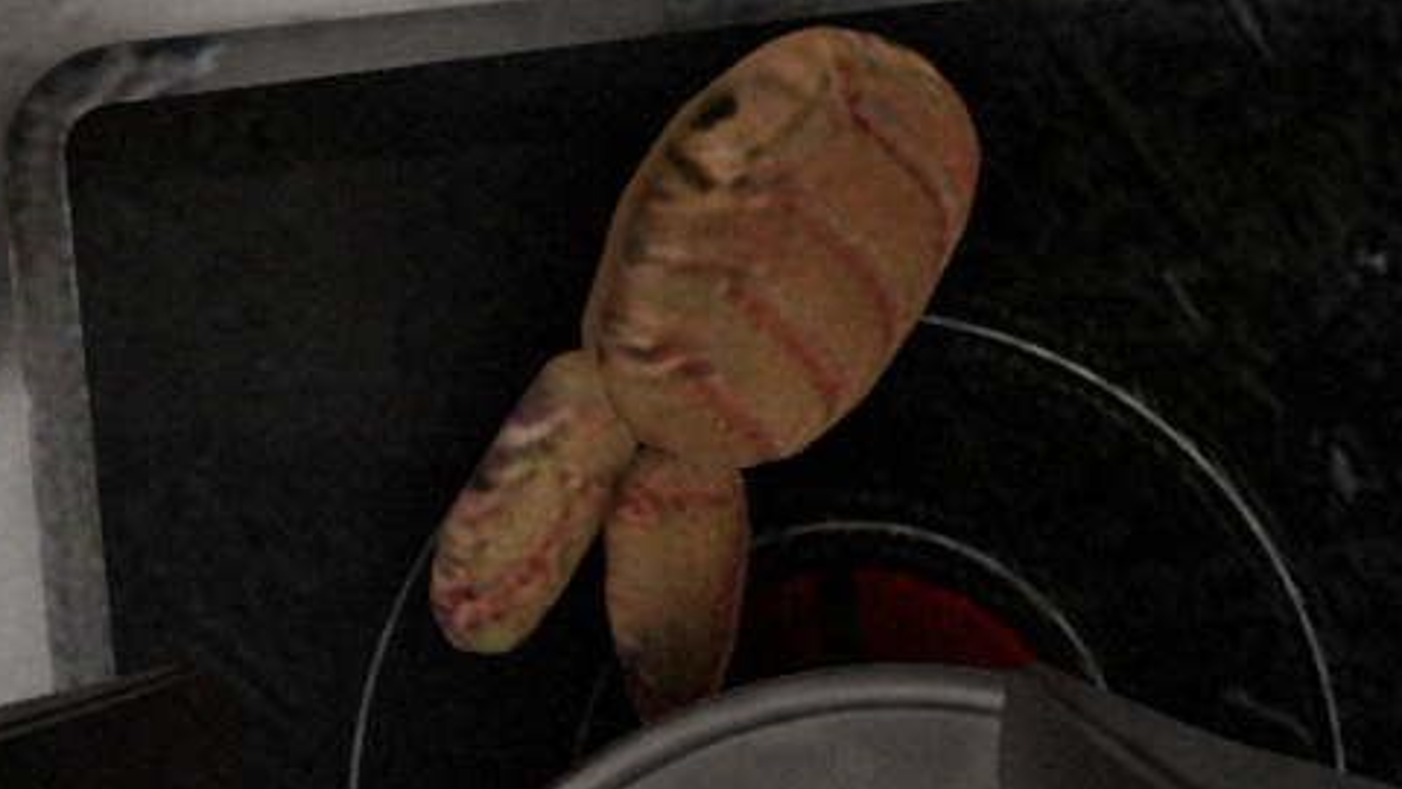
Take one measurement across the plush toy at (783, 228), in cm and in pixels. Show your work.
Actual size ≈ 6.0 cm
Edges: (604, 562), (886, 38)
Apparent size = √((886 − 604)² + (562 − 38)²) = 595 px
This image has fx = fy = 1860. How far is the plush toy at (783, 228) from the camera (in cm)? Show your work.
Depth = focal length × actual size ÷ apparent size = 1860 × 6.0 ÷ 595 = 18.8 cm
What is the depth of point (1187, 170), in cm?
20.5
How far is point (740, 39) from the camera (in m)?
0.204
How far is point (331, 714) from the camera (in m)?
0.199
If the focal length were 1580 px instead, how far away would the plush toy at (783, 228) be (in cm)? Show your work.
Depth = focal length × actual size ÷ apparent size = 1580 × 6.0 ÷ 595 = 15.9 cm
